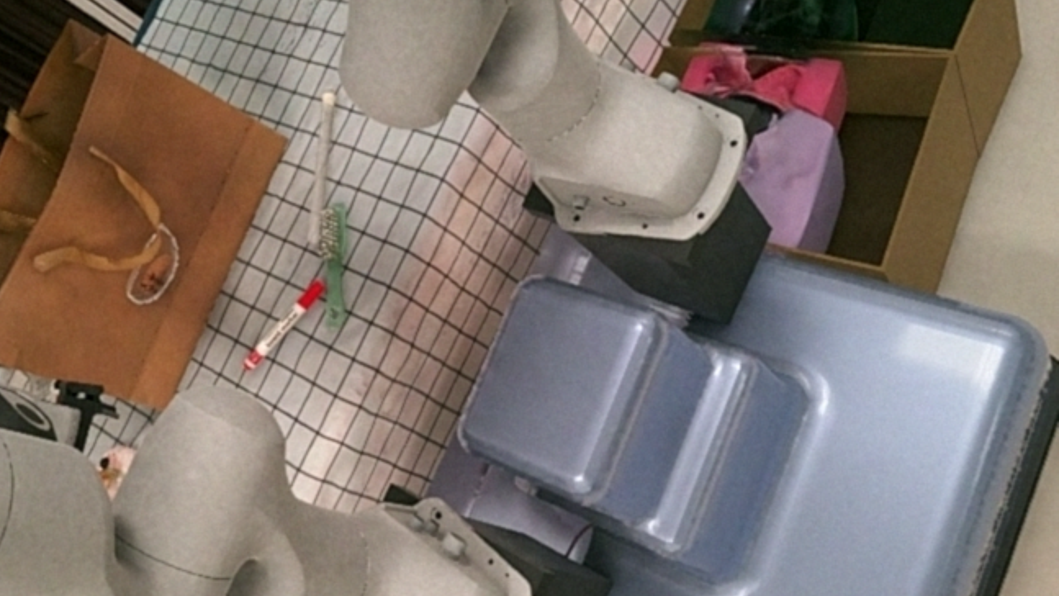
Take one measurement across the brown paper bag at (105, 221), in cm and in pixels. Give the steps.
Actual size ≈ 39.2 cm
Opposite edges: (37, 374), (173, 70)
Size in pixels = √((173 - 37)² + (374 - 70)²) = 333 px
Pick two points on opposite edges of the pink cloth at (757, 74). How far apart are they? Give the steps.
Actual size ≈ 21.9 cm
Opposite edges: (697, 57), (845, 99)
Size in pixels = √((845 - 697)² + (99 - 57)²) = 154 px
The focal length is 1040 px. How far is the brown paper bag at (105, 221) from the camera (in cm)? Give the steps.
Distance = focal length × actual size / size in pixels = 1040 × 39.2 / 333 = 122.4 cm
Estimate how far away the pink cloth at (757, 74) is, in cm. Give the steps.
Distance = focal length × actual size / size in pixels = 1040 × 21.9 / 154 = 147.9 cm
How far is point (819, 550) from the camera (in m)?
1.204
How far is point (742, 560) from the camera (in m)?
1.230
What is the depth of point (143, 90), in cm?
121.9
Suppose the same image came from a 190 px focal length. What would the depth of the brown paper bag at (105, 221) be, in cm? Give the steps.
Distance = focal length × actual size / size in pixels = 190 × 39.2 / 333 = 22.4 cm
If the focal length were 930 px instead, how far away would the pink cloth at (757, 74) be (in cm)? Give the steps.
Distance = focal length × actual size / size in pixels = 930 × 21.9 / 154 = 132.3 cm
